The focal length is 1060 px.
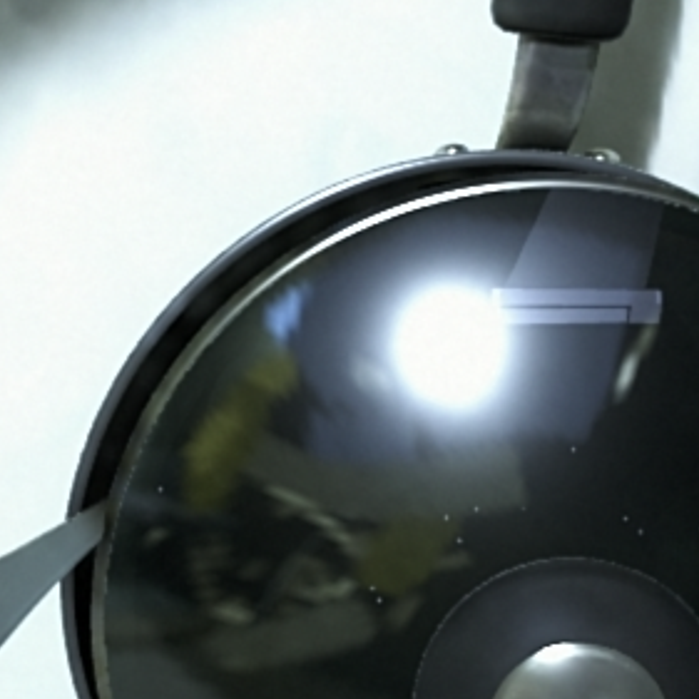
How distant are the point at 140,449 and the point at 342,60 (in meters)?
0.16

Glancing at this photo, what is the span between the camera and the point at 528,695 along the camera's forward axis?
164 mm

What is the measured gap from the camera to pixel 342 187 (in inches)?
8.46

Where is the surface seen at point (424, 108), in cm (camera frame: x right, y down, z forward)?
(2.2, -7.1, 32.8)

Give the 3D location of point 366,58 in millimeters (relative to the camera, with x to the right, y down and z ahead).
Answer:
(5, -85, 327)

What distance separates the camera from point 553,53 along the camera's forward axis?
218 mm

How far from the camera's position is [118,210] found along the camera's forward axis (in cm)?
32.8

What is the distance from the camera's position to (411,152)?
1.080 feet

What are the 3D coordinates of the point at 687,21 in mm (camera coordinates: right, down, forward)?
(101, -96, 329)

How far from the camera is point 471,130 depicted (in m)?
0.33

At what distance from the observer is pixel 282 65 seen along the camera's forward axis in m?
0.33

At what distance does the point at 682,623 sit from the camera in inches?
6.69

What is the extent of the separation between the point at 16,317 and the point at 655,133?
0.20 meters

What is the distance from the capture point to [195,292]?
0.708ft
